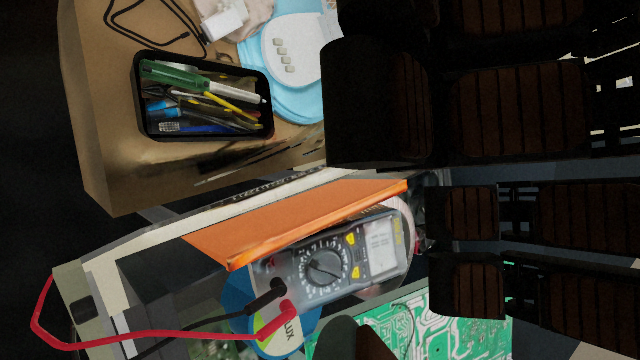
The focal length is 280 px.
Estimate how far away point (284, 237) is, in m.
0.192
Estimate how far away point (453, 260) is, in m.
0.097
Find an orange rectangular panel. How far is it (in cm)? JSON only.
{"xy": [308, 216], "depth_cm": 22.1}
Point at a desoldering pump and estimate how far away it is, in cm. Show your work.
Location: (162, 73)
Edges: (139, 67), (261, 97)
Span in pixels = sqrt((261 - 139)^2 + (97 - 67)^2) = 126 px
Actual span ≈ 16.9 cm
Distance = focal length * actual span / span in pixels = 280 * 16.9 / 126 = 37.6 cm
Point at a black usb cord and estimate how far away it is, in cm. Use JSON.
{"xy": [107, 12], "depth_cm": 35.6}
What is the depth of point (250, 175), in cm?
52.1
